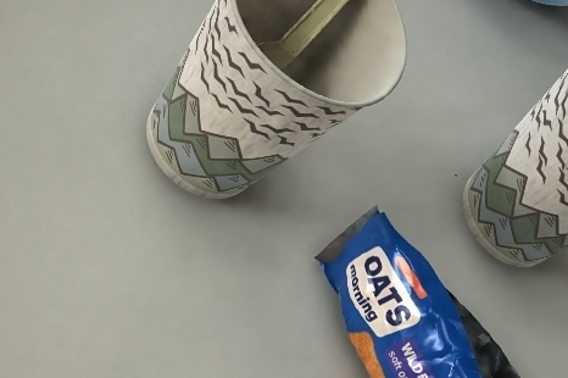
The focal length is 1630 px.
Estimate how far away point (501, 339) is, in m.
0.83
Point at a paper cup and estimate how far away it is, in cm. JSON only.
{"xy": [562, 162], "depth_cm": 78.4}
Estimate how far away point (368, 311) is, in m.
0.76
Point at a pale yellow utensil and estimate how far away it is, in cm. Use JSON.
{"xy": [283, 53], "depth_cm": 74.4}
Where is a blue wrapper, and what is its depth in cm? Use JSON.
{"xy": [411, 323], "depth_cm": 75.5}
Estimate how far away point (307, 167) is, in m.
0.81
